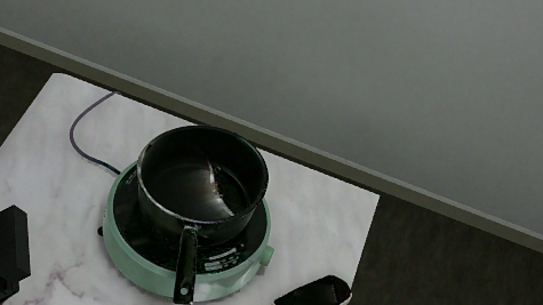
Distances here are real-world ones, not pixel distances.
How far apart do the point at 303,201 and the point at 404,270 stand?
94.2cm

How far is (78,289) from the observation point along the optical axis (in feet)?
4.943

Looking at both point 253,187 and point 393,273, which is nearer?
point 253,187

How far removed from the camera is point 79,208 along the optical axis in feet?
5.269

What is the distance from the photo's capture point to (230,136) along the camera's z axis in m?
1.582

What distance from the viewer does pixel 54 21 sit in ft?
8.820

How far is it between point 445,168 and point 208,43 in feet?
2.343

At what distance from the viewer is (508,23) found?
7.415 ft

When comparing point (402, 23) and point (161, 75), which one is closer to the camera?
point (402, 23)

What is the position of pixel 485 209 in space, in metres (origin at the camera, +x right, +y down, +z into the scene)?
(0.583, 0.156, 2.695)

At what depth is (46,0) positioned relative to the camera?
2643mm

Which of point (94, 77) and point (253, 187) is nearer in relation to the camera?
point (253, 187)

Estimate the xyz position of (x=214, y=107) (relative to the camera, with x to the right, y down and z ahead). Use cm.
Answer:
(-16.0, -12.5, 273.6)

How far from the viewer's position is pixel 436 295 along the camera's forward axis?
2557 mm

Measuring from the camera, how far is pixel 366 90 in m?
2.527

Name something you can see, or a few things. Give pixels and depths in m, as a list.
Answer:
- black saucepan (167, 207): 1.561 m

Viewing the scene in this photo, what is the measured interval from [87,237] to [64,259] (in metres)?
0.058

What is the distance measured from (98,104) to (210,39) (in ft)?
2.757
